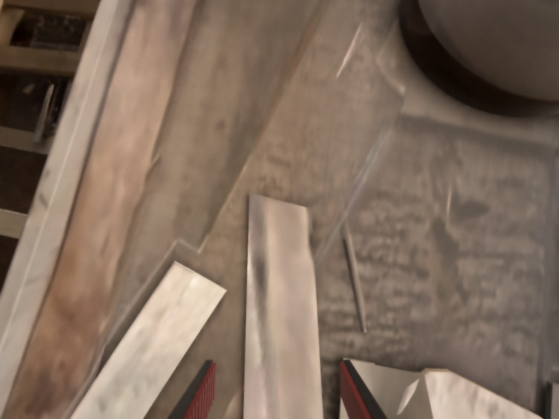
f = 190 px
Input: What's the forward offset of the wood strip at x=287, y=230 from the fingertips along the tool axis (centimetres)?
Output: Looks like 2.6 cm.
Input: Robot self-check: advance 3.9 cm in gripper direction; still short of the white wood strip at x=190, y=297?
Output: no
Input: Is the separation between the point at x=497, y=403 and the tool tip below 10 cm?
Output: no
